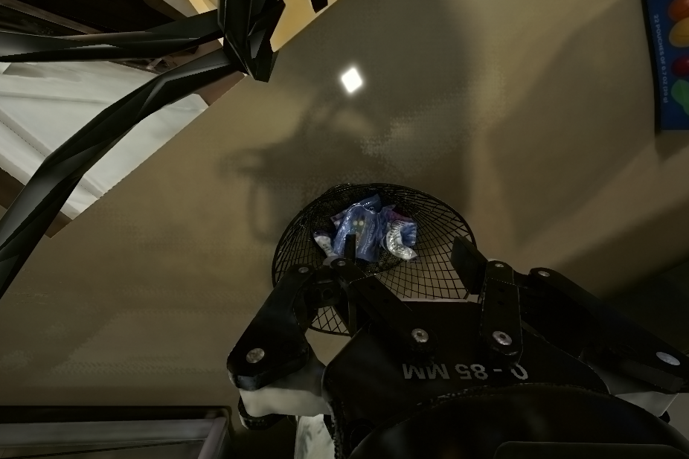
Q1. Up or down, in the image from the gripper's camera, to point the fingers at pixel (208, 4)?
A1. up

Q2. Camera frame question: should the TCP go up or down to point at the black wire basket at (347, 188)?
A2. up

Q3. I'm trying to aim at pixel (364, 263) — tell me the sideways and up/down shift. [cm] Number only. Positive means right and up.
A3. -2.5, -10.3

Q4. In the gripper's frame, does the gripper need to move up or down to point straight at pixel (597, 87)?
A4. up

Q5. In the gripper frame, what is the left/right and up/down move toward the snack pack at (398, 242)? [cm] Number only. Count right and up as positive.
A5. 1.1, -3.6

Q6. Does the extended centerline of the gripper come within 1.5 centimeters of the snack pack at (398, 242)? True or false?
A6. false

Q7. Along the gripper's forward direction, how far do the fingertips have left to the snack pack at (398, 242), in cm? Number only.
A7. 7.6

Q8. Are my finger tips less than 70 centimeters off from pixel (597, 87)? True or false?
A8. true

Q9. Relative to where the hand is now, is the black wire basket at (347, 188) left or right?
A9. left

